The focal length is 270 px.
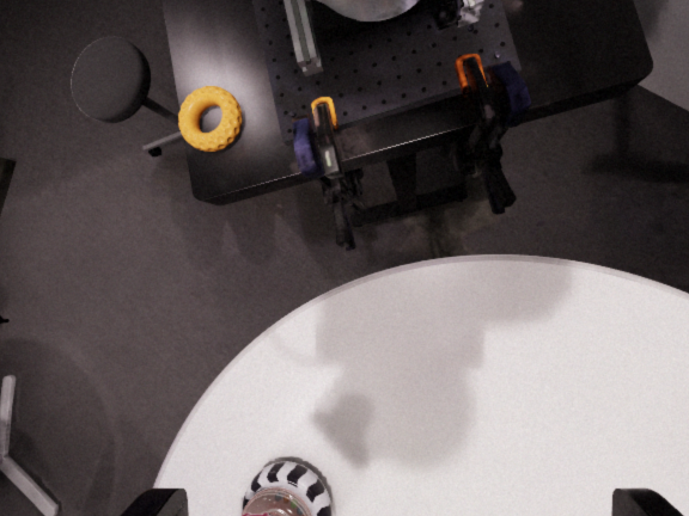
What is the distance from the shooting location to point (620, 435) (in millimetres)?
248

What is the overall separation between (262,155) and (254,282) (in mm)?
1279

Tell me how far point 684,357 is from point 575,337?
4.08 inches

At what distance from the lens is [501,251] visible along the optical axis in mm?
1227

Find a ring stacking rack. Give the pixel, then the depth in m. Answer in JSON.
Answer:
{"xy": [279, 471], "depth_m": 0.325}

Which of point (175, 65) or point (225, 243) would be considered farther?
point (225, 243)

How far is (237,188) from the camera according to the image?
0.39m

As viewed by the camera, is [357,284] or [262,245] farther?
[262,245]

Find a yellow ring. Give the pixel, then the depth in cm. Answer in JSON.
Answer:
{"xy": [218, 96], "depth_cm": 37.7}

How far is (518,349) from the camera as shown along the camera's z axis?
27.6 cm

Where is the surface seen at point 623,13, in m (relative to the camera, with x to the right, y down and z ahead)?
(0.331, -0.290, 0.262)

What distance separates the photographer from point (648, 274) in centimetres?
105.0

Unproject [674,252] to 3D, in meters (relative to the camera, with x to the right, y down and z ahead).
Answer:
(1.512, -0.025, 1.022)

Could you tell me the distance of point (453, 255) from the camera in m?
1.29

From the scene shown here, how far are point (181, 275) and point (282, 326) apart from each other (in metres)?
1.59

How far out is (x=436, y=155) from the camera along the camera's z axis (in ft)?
4.33

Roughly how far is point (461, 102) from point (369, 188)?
111.5 cm

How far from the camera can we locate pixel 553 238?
45.78 inches

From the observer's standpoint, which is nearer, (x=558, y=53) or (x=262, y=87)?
(x=558, y=53)
